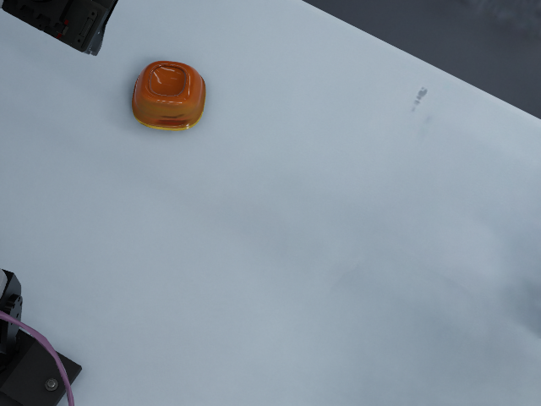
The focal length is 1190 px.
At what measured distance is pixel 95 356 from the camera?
143.0 cm

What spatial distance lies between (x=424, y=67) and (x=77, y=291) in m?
0.565

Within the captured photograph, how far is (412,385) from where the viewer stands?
1428mm

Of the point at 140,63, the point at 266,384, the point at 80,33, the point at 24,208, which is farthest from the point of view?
the point at 140,63

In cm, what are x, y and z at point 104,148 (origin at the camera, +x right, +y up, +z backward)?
(-21.8, 7.2, -155.9)

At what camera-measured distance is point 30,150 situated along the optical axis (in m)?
1.554

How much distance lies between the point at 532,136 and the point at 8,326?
735 millimetres

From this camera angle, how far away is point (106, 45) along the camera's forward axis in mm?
1632

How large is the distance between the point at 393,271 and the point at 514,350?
0.177 meters

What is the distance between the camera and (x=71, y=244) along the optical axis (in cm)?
149.5

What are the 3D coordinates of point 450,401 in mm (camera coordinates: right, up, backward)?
(216, -237, -1421)

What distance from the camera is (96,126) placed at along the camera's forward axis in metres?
1.574

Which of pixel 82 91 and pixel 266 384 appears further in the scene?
pixel 82 91

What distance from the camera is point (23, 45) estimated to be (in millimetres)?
1627

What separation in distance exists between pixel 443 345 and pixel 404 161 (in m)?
0.259

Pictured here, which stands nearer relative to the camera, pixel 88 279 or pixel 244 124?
pixel 88 279

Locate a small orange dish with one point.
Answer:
(161, 94)

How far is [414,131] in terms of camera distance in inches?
62.53
